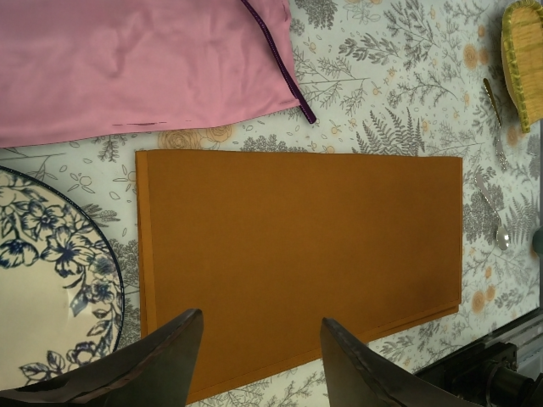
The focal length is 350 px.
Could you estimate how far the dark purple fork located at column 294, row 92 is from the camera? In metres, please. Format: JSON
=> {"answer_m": 0.374}
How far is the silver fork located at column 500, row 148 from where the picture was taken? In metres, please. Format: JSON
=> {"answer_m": 0.607}
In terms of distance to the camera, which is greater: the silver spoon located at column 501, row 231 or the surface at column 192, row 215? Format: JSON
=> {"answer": "silver spoon located at column 501, row 231"}
